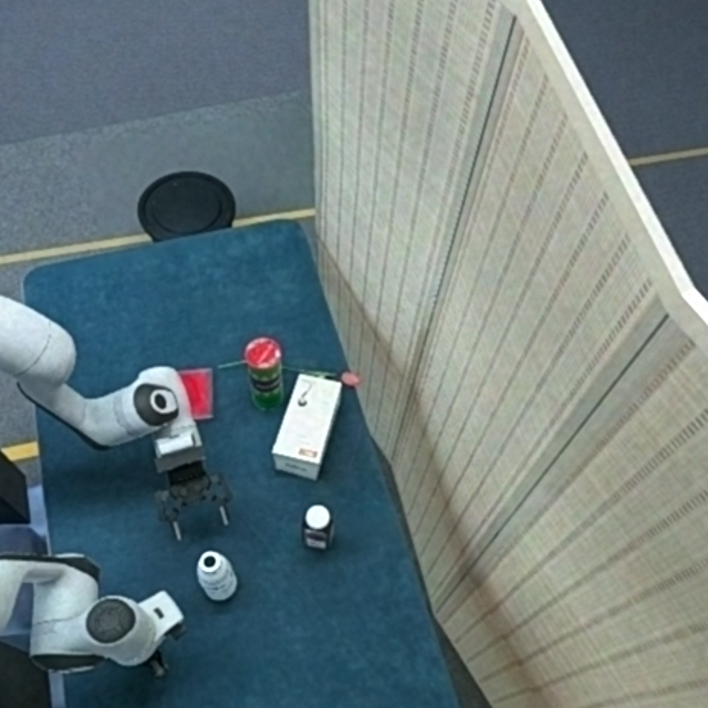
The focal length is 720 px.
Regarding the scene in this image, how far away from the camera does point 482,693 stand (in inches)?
82.60

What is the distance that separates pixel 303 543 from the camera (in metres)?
1.551

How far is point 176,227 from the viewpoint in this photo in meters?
2.549

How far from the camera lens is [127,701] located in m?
1.377

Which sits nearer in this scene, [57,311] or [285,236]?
[57,311]

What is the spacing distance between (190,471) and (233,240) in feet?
2.497

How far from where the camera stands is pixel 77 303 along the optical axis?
183.4 centimetres

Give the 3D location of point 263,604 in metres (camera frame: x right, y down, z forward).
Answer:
(-0.187, 0.520, 1.481)

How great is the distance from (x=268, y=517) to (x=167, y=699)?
40.5 centimetres

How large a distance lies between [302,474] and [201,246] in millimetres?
702

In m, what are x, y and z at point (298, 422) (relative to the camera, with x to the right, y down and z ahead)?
(-0.122, 0.153, 1.599)

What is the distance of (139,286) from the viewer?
187.0 cm

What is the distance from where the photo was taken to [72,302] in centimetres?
183.5

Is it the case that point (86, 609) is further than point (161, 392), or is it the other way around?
point (161, 392)

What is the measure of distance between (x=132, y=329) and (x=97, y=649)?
88.4 cm

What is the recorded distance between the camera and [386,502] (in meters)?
1.608

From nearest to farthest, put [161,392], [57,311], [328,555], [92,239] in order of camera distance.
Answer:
[161,392] → [328,555] → [57,311] → [92,239]

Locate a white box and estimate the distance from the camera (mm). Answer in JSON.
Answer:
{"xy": [298, 436], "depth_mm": 1582}
